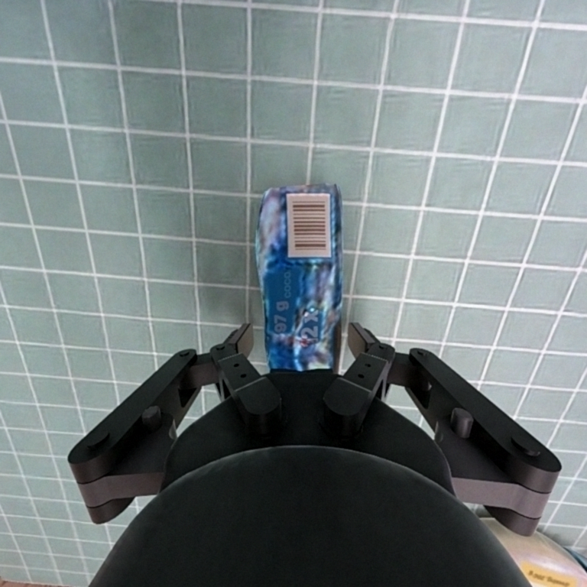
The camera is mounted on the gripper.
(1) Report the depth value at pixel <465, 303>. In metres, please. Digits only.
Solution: 0.160
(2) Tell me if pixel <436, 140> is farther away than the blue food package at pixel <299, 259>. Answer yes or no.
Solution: Yes.
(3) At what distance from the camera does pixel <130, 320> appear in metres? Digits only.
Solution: 0.173
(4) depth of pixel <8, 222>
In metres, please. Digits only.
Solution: 0.155
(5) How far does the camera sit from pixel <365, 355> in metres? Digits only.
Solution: 0.086
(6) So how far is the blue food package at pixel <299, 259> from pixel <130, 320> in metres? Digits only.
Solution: 0.182
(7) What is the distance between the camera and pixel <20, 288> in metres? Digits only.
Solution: 0.169
